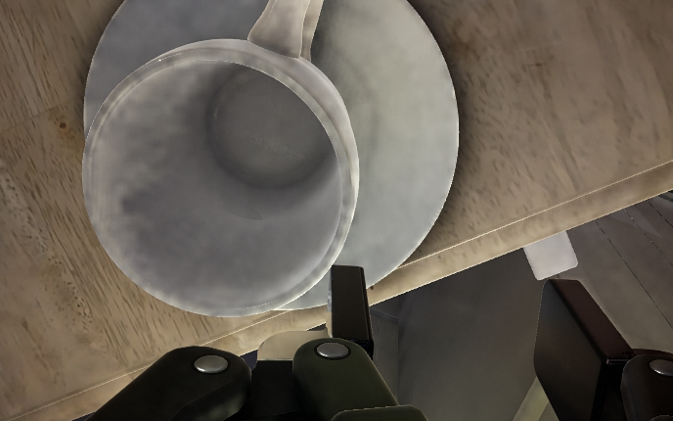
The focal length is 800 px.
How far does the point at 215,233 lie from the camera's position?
1.105ft

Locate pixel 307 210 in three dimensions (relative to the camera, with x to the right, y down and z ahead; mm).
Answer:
(-13, 0, 348)

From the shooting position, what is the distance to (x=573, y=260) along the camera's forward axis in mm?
456

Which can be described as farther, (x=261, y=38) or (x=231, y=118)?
(x=231, y=118)

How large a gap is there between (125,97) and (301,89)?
6.2 cm

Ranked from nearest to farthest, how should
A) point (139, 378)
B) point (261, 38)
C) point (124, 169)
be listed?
1. point (139, 378)
2. point (261, 38)
3. point (124, 169)

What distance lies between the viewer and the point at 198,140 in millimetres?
366

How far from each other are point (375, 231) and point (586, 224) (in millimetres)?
500

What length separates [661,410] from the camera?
11.2 centimetres

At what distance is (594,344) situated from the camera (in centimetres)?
13.8

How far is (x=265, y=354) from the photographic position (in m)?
0.132

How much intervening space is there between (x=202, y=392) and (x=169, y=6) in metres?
0.276

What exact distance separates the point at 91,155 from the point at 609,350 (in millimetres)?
190

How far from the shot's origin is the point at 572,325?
0.149 m

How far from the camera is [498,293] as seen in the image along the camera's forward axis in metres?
0.690

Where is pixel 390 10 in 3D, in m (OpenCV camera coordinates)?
(0.023, -0.085, 0.343)

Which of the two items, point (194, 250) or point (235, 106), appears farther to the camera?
point (235, 106)
